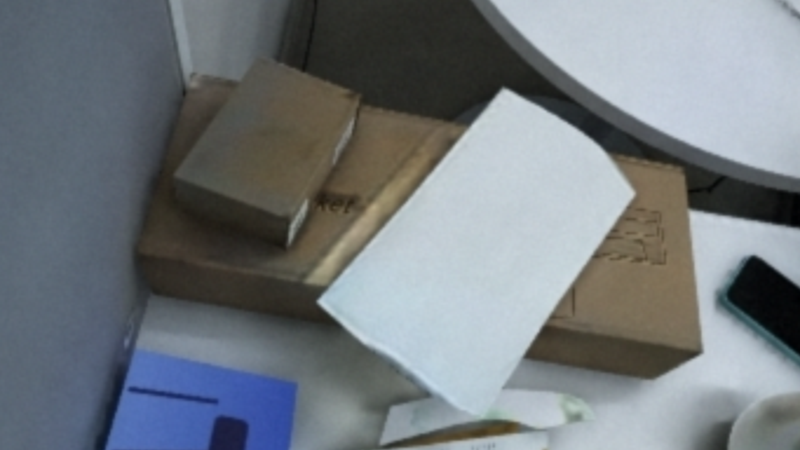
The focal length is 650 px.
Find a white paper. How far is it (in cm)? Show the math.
Pixel: (458, 233)
Endpoints: (415, 192), (555, 304)
Size in the image = sqrt((555 - 415)**2 + (304 - 192)**2) = 179 px
True size ~ 14.2 cm
Distance = focal length * true size / size in the image = 650 * 14.2 / 179 = 51.6 cm
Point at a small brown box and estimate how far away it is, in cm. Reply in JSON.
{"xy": [259, 186], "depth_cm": 46.1}
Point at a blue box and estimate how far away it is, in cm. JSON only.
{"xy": [184, 427], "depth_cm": 46.6}
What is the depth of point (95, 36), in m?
0.358
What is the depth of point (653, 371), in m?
0.564
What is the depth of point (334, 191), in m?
0.529
